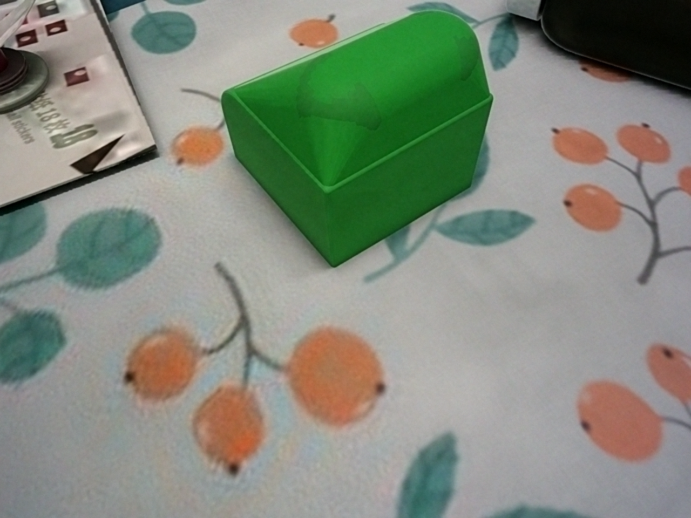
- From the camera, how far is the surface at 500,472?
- About 129 millimetres.
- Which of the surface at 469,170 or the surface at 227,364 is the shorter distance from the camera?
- The surface at 227,364.
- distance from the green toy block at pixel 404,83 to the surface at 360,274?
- About 63 millimetres.
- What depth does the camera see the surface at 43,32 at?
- About 229 millimetres.
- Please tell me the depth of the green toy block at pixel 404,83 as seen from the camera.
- About 128 millimetres.
